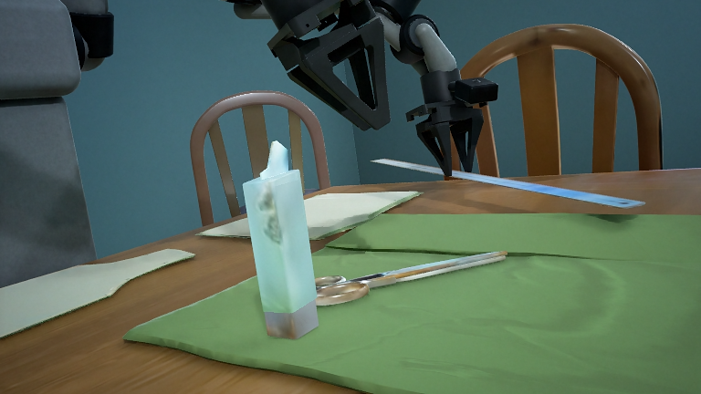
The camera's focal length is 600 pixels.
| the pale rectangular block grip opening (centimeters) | 3.8 |
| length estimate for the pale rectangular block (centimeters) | 10.3 |
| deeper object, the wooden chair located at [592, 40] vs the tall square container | wooden chair |
